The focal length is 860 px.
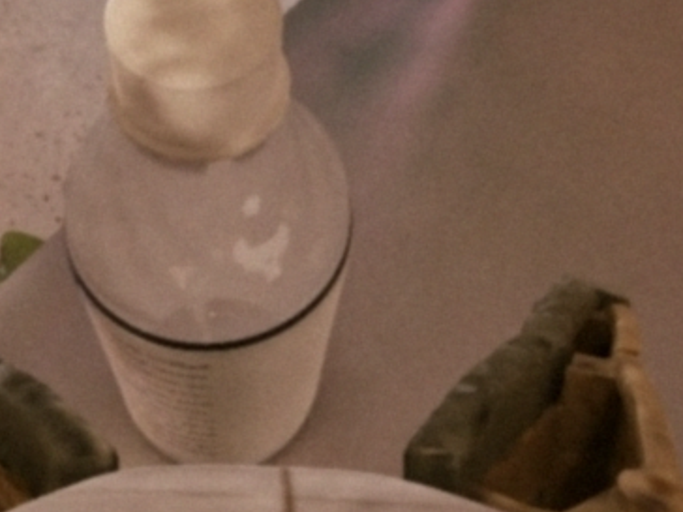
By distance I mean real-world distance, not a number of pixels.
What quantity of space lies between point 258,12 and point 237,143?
22mm

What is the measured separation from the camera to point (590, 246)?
0.353 metres

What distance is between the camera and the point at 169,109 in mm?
133

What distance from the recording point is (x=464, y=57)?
38.8 centimetres

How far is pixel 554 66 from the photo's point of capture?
1.280ft

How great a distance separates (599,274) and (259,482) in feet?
0.932

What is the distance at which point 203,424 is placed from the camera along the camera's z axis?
232 millimetres

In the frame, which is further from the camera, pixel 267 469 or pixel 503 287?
pixel 503 287

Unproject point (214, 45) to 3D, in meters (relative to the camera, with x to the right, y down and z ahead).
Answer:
(-0.019, -0.032, 0.130)

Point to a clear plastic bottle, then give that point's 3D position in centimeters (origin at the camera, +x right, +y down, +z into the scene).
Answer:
(179, 89), at (-2.4, -2.5, 12.7)

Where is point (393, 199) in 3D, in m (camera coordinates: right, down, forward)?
(0.021, -0.023, 0.353)

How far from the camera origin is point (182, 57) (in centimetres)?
12.8

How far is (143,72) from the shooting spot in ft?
0.417

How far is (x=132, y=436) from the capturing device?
0.301 metres

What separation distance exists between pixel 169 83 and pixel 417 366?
0.703ft

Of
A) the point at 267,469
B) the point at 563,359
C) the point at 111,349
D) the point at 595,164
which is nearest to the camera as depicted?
the point at 267,469

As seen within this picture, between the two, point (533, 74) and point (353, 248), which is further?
point (533, 74)

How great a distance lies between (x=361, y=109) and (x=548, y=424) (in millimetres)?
245
